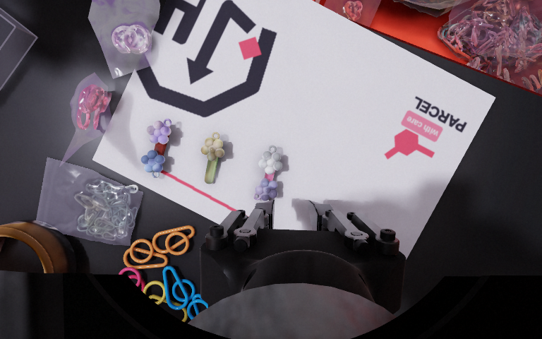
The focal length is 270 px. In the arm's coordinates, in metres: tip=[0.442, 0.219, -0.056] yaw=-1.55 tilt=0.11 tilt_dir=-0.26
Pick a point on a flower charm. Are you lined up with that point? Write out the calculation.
Flower charm: at (267, 186)
Where the gripper would land: (289, 197)
Offset right in the picture ≈ -0.023 m
Offset up in the picture ≈ 0.013 m
Picture right, in the arm's axes = (cos(yaw), sin(yaw)) = (cos(-1.55), sin(-1.55)) = (0.021, -1.000)
Picture up, in the arm's axes = (-sin(yaw), cos(yaw)) = (1.000, 0.021)
Move = offset right × picture right + offset up × picture up = -0.023 × (0.021, -1.000) + 0.013 × (1.000, 0.021) = (0.013, 0.023) m
Goal = tip + move = (0.442, 0.219) + (0.013, 0.023) = (0.455, 0.242) m
Distance to move = √(0.013² + 0.023²) = 0.026 m
Lined up (within 0.02 m)? 0.026 ≥ 0.02, so no
